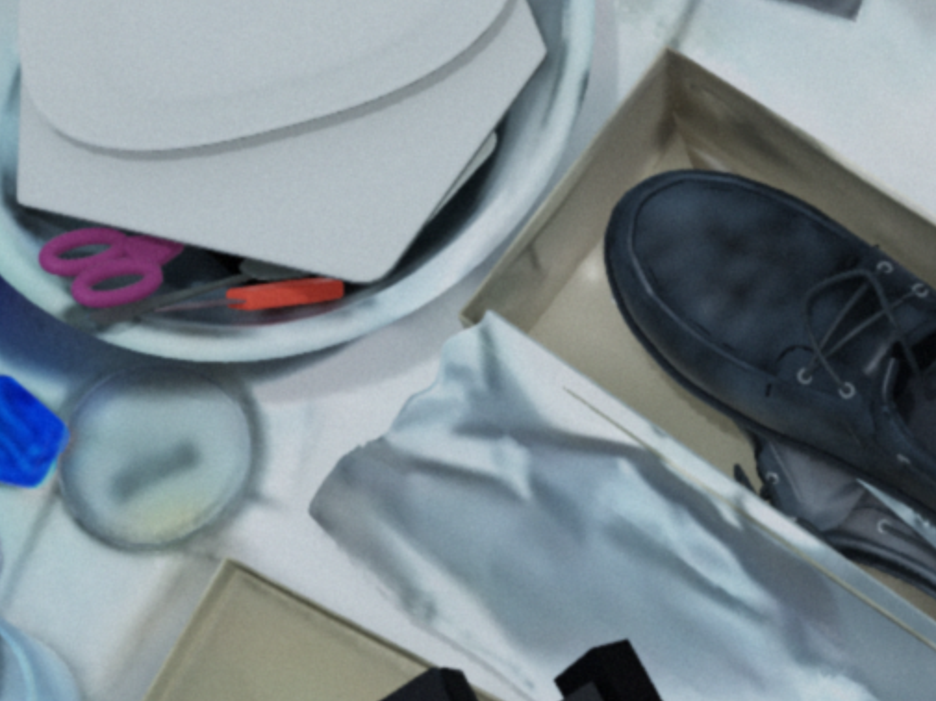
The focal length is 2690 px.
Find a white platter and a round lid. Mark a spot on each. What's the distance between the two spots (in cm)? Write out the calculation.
White platter: at (295, 10), depth ≈ 126.8 cm
Round lid: at (180, 479), depth ≈ 127.6 cm
Offset in the image plane ≈ 22.9 cm
Depth offset = 127.6 - 126.8 = 0.8 cm
Straight-line distance = √(offset in the image plane² + depth offset²) = √(22.9² + 0.8²) = 22.9 cm
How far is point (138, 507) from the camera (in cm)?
127.3
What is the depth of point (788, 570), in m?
1.138
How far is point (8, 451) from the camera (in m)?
1.272
